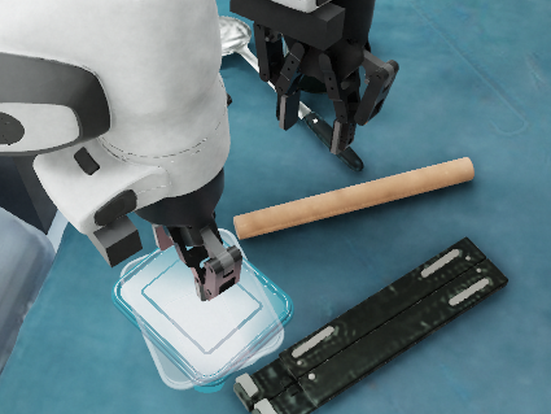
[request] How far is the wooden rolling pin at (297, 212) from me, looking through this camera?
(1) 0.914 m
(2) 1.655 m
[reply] (1) 0.914 m
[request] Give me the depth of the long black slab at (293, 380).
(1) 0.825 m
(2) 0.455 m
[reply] (1) 0.825 m
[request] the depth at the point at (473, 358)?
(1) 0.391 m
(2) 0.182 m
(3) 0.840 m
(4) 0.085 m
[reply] (3) 0.840 m
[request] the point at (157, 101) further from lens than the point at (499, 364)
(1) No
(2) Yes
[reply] (1) No
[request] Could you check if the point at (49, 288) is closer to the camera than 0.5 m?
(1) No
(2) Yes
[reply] (1) No
